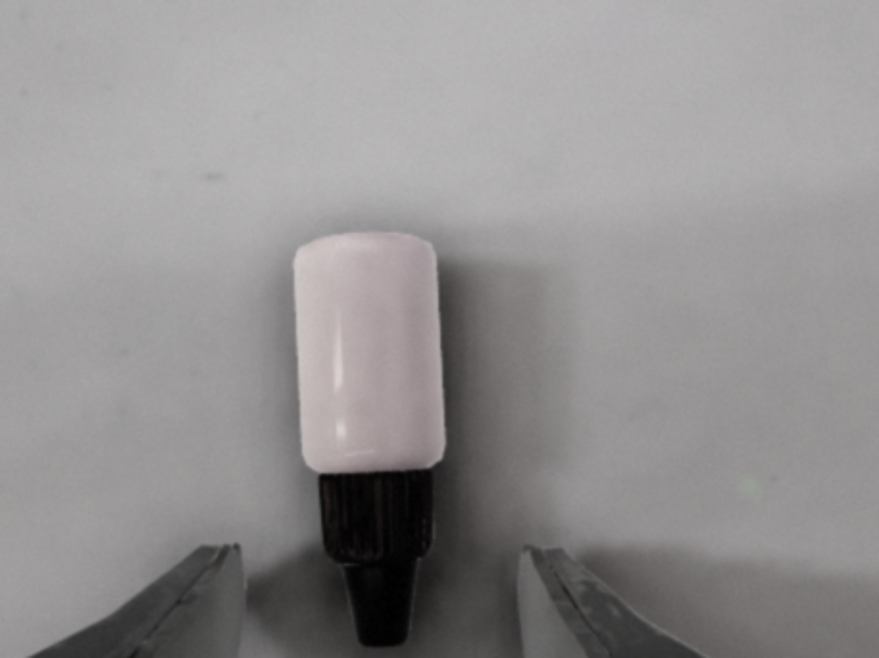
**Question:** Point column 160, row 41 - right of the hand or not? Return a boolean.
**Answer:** false

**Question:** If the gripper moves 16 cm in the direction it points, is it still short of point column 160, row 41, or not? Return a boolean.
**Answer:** false

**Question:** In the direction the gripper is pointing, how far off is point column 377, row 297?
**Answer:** ~1.8 cm

